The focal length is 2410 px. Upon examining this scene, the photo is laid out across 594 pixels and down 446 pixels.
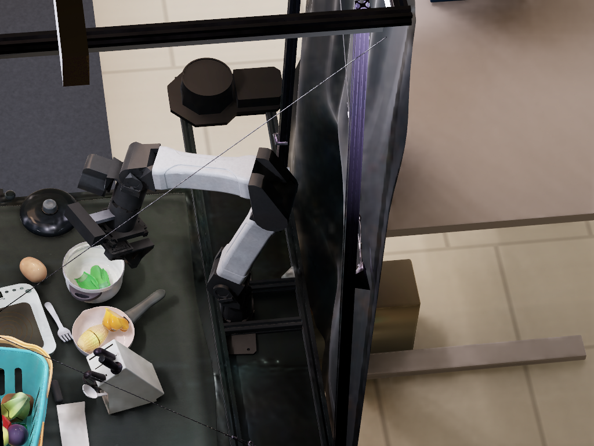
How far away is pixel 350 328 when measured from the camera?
391.3cm

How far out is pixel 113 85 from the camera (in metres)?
5.912

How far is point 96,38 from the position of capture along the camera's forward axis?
128.09 inches

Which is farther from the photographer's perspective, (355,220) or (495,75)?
(495,75)

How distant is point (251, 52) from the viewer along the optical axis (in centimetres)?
600.3

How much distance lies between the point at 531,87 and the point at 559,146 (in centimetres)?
16.3

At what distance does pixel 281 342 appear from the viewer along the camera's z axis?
4538 mm

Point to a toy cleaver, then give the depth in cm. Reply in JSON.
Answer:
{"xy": [69, 434], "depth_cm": 438.2}

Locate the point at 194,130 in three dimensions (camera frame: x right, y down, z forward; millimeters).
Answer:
(-250, -223, 5837)

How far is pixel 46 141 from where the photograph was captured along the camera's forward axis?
18.984ft

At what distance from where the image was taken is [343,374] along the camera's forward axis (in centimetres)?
402.1

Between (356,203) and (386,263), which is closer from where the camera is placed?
(356,203)

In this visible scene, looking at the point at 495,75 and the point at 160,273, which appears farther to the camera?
the point at 495,75

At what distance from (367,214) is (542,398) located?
171.1cm

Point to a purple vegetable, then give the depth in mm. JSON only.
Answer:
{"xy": [18, 439], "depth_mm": 4305}

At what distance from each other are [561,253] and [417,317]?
0.484 m

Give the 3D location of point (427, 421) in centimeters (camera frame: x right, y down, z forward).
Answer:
(29.1, 44.2, 535.4)

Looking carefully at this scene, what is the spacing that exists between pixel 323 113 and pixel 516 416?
1.287m

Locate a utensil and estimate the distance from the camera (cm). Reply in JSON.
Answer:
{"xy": [52, 312], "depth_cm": 454.1}

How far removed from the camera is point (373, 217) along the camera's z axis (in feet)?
12.353
